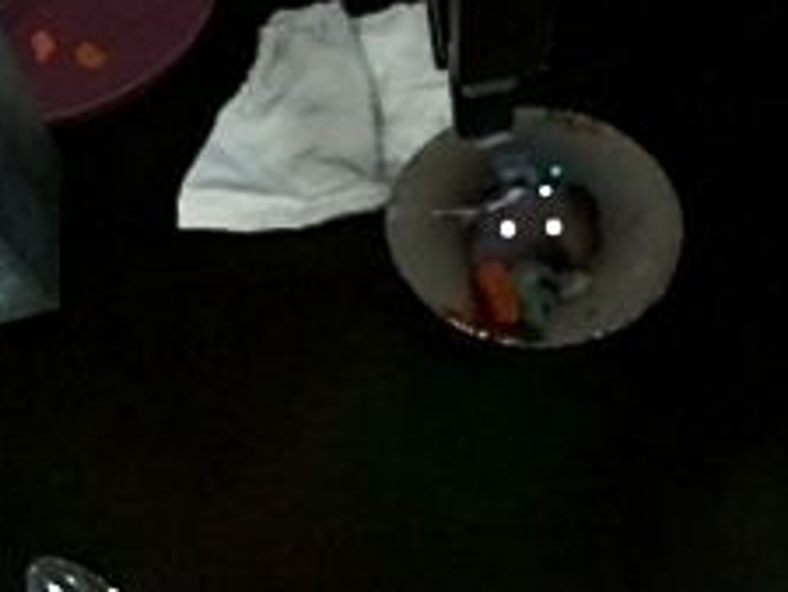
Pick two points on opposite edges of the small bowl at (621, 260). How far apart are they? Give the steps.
Actual size ≈ 12.3 cm
Edge pixels: (399, 272), (676, 199)
Apparent size = √((676 - 399)² + (272 - 199)²) = 286 px
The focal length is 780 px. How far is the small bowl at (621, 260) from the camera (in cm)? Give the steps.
Depth = focal length × actual size / apparent size = 780 × 12.3 / 286 = 33.5 cm
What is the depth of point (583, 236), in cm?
37.2
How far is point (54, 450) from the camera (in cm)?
31.1
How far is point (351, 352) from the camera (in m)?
0.347
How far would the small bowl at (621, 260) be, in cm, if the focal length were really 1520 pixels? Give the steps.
Depth = focal length × actual size / apparent size = 1520 × 12.3 / 286 = 65.4 cm
